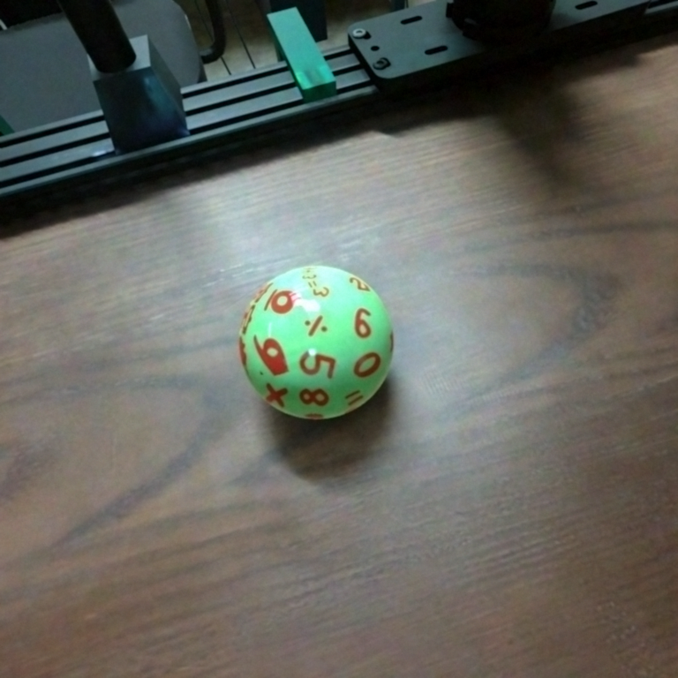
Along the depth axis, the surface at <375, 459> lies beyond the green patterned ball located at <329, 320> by 4.0 centimetres.
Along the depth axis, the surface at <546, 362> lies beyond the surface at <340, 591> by 3.7 centimetres.
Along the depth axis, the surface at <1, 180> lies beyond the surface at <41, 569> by 7.9 centimetres.
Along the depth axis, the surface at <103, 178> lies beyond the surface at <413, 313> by 4.7 centimetres.
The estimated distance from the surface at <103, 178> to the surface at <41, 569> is 22.3 centimetres.
